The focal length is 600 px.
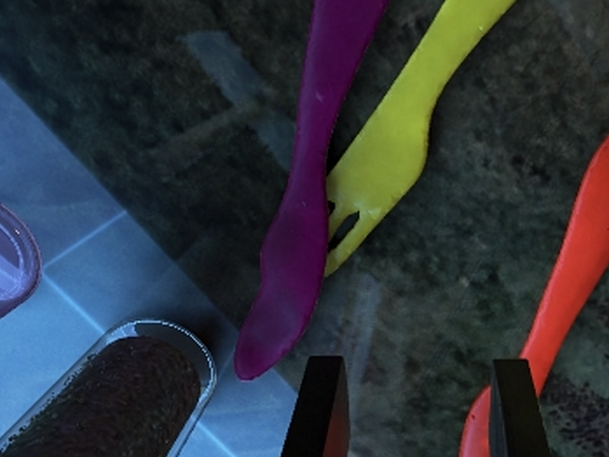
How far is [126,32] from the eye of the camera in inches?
7.50

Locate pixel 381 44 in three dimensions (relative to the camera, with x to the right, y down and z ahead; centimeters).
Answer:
(2.3, -5.3, 17.6)

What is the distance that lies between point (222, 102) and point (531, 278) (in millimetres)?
112

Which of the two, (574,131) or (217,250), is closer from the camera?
(574,131)

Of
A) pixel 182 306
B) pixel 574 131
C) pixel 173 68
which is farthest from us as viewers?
pixel 182 306

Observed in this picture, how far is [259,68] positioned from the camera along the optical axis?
186 millimetres

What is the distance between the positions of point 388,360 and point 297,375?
3.4cm

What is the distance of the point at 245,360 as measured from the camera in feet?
0.704

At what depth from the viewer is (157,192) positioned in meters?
0.206

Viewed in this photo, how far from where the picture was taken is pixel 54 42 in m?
0.196

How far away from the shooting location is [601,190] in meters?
0.170

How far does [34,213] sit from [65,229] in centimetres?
1.0

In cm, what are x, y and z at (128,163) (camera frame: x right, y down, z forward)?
(-5.2, -1.9, 20.5)

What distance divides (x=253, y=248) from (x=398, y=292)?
0.165 feet

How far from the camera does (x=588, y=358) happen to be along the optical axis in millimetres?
195

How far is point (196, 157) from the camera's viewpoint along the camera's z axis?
0.654 feet

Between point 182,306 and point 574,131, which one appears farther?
point 182,306
